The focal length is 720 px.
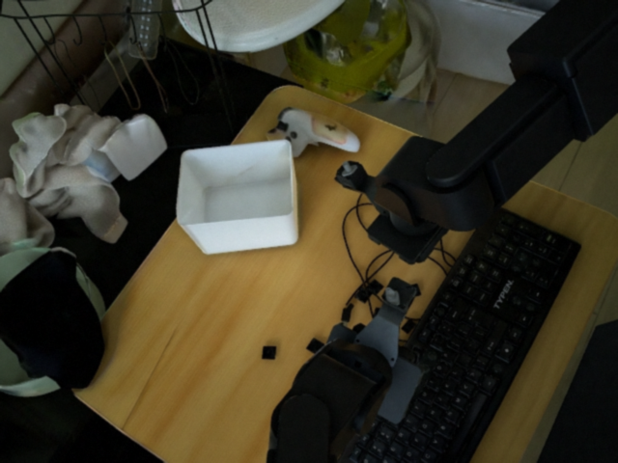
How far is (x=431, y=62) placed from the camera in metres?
1.461

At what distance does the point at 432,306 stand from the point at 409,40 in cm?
68.0

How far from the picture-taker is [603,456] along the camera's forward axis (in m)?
1.071

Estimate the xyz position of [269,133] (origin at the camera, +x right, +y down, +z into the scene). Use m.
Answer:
(-0.059, -0.147, 1.076)

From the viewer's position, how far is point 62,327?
0.966 m

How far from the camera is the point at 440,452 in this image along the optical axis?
0.841 meters

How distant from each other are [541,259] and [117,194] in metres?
0.653

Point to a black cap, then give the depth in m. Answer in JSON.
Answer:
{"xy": [67, 330], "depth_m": 0.966}

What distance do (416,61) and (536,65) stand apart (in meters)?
0.853

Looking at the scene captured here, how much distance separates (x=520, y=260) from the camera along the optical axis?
0.944 m

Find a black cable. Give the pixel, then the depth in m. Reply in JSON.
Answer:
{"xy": [348, 310], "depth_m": 0.950}

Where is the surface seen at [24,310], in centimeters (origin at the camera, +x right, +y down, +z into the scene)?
(-38.6, 10.7, 97.4)

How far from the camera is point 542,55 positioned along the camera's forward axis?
676 mm

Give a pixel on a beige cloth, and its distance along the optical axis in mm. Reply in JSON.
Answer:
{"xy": [44, 161], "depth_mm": 1061}

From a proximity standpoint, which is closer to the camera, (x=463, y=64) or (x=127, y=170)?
(x=127, y=170)

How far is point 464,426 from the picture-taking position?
84.6 cm

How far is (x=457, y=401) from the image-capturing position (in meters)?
0.861

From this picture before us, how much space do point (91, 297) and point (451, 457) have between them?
53.8cm

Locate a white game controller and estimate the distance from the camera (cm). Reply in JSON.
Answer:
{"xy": [303, 134], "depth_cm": 105.6}

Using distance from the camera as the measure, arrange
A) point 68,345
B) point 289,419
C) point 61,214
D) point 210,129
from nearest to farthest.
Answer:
point 289,419 < point 68,345 < point 61,214 < point 210,129

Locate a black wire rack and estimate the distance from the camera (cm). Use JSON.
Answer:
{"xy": [200, 124], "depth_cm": 122.7}

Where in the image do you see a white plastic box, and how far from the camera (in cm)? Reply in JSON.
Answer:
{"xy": [228, 196], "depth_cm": 106.8}

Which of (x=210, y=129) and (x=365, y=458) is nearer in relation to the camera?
(x=365, y=458)
